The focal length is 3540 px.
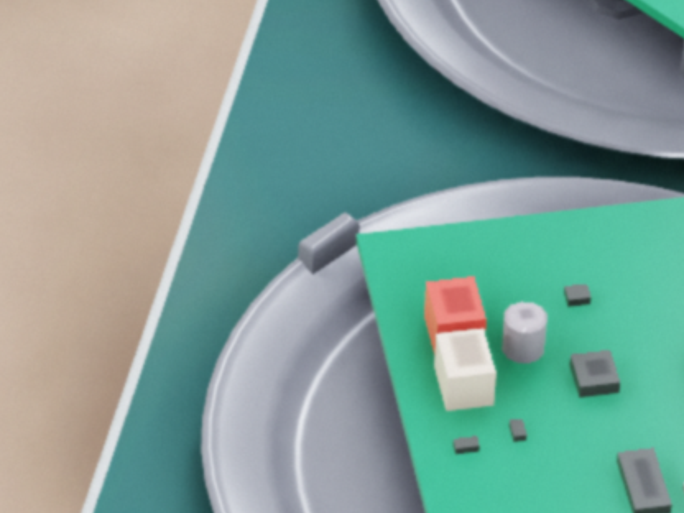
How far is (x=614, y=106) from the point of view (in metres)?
0.467

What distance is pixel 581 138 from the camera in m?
0.456

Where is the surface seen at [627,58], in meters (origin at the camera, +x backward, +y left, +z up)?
(-0.473, -0.038, 0.026)

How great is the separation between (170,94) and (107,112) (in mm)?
29

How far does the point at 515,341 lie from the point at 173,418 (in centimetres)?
4.4

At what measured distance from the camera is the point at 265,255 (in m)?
0.450

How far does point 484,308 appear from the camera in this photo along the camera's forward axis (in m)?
0.424

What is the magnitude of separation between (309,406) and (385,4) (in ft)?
0.231

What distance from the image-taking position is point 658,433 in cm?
41.0

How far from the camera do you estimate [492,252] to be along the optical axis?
1.413 ft

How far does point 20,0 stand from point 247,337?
117.9 centimetres

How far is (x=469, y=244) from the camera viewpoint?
0.432 metres

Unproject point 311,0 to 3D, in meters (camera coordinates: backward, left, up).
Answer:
(-0.485, 0.004, 0.035)

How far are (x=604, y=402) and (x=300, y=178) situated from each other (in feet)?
0.214

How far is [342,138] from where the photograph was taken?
18.34 inches

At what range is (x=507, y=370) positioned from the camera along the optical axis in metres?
0.417

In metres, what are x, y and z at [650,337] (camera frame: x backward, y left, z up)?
(-0.421, -0.037, -0.010)
